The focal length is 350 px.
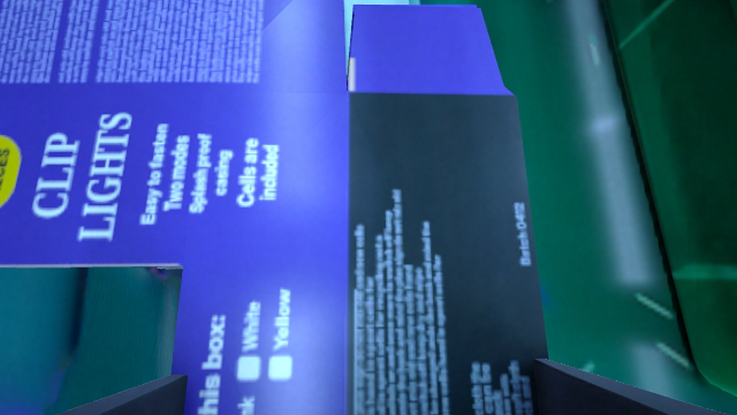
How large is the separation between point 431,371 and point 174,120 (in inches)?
3.12

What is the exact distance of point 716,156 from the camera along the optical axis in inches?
6.08

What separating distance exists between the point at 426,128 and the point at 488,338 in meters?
0.048

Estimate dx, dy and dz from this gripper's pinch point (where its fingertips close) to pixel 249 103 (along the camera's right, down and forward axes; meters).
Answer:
(-0.027, -0.065, 0.005)

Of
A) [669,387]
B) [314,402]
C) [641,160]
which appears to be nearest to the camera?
[314,402]

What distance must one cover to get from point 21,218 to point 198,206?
0.038m

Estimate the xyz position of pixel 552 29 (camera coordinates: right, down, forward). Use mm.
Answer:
(114, -110, 218)

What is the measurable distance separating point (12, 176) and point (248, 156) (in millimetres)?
53

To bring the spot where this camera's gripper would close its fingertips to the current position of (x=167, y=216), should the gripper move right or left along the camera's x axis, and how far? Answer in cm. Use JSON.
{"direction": "left", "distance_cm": 4.3}

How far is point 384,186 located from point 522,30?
196 mm

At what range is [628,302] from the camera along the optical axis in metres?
0.189

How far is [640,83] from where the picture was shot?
0.193 metres

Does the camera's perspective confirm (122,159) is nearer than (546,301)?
Yes

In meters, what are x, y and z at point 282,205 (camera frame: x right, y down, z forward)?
(-0.019, 0.000, 0.078)

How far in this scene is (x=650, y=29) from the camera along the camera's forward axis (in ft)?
0.601

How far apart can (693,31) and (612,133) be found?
0.059 m

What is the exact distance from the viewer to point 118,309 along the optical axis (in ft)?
0.588

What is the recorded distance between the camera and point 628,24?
0.197 m

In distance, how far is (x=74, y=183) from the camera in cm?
7.9

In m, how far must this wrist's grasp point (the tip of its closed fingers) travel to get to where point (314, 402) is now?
0.014

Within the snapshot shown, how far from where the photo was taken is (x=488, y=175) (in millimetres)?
82

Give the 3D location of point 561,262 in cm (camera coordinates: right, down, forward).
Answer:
(10.5, 3.0, 19.3)

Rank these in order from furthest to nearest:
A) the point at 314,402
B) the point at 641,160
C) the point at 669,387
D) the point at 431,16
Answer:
the point at 641,160 > the point at 669,387 > the point at 431,16 > the point at 314,402

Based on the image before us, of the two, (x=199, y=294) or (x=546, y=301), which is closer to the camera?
(x=199, y=294)

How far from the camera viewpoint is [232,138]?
0.081 metres

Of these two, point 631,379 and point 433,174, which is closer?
point 433,174

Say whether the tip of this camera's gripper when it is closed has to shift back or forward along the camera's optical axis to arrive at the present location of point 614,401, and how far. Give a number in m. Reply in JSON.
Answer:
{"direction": "back", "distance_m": 0.029}
